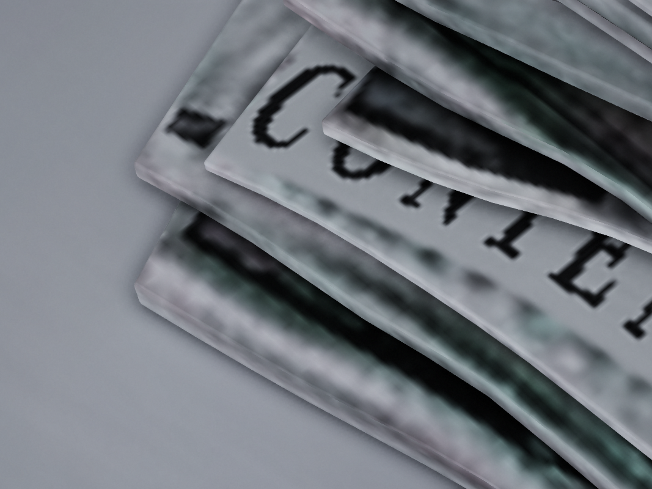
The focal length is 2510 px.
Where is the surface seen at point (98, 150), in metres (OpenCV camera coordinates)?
(-0.047, -0.019, 0.517)

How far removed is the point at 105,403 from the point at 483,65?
97 mm

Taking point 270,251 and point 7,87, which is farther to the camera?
point 7,87

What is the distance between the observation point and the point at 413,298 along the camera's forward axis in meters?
0.465

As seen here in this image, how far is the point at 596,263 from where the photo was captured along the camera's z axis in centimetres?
45.6

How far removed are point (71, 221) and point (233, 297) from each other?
4.5cm

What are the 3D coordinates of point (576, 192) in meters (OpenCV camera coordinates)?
(0.045, -0.009, 0.450)

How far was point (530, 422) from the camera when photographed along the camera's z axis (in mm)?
449

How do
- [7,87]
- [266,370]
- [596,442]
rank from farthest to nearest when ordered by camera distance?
[7,87] → [266,370] → [596,442]

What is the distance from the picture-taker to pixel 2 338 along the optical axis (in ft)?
1.615

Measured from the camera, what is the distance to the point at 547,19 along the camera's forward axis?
0.444m

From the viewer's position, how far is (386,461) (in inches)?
18.29

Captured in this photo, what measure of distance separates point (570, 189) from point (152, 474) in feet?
0.311

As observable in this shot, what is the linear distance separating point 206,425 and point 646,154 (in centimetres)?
9.8

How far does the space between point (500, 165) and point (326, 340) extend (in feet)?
0.157

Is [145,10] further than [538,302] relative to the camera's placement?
Yes

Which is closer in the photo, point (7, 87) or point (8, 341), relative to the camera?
point (8, 341)

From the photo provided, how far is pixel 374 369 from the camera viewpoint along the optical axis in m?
0.467

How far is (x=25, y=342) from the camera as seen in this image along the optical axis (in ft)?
1.611

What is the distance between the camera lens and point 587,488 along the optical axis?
449 millimetres

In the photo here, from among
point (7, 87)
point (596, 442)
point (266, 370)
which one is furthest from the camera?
point (7, 87)

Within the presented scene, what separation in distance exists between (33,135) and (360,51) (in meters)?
0.084

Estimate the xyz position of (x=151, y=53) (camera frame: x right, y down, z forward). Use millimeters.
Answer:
(-37, -40, 530)
